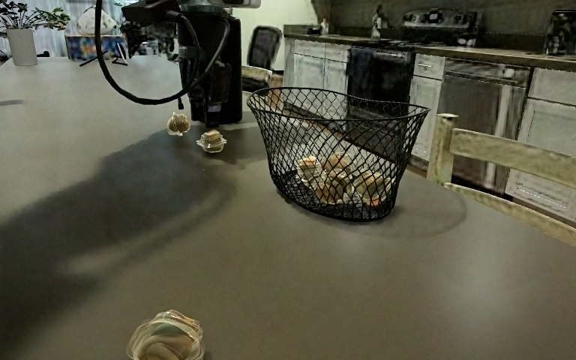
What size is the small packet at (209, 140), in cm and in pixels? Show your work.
Physical span ≈ 3.5 cm
Opposite edges: (203, 134), (221, 150)
Span in pixels = √((221 − 203)² + (150 − 134)²) = 24 px
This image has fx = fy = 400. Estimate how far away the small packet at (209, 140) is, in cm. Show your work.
Depth = focal length × physical span ÷ span in pixels = 400 × 3.5 ÷ 24 = 58.3 cm
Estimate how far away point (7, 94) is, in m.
1.010
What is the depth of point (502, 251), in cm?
36.7
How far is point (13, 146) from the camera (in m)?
0.619
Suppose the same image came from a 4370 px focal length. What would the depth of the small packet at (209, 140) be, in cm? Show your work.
Depth = focal length × physical span ÷ span in pixels = 4370 × 3.5 ÷ 24 = 637.3 cm
